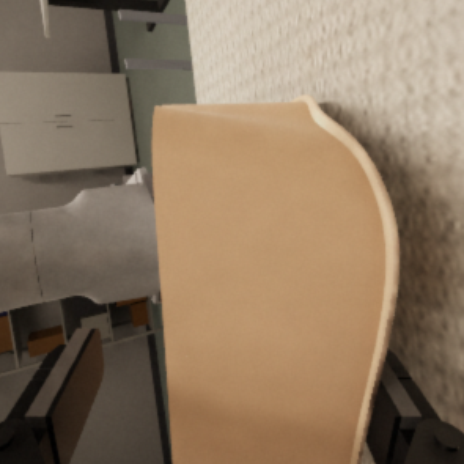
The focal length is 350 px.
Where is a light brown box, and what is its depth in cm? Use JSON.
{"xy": [232, 238], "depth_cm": 8.8}
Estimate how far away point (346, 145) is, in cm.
9.9
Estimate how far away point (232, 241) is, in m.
0.09
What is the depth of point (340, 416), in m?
0.10
